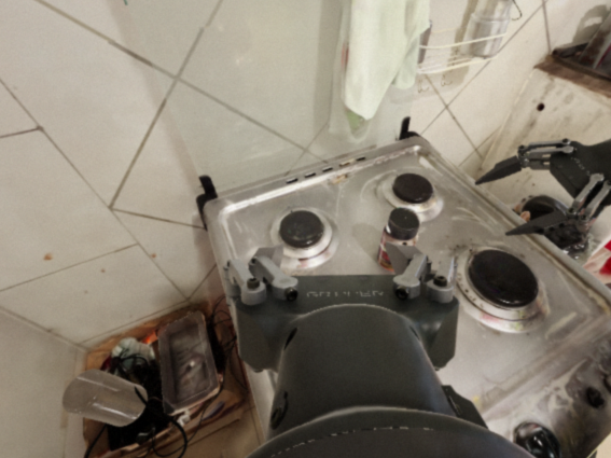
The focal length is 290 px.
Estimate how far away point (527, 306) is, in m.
0.39
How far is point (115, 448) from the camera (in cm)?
81.7
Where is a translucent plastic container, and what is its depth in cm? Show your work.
Location: (192, 379)
Opposite edges: (174, 321), (193, 406)
Apparent size = √((193 - 174)² + (406 - 321)²) = 87 px
True size ≈ 26.7 cm
Depth = focal length · true size / apparent size = 290 · 26.7 / 87 = 89.0 cm
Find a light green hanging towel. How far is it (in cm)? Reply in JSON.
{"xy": [391, 46], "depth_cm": 52.0}
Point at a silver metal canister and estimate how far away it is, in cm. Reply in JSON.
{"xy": [486, 13], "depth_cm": 63.8}
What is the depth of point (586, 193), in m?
0.31
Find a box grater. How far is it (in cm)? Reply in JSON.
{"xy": [607, 42], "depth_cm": 84.0}
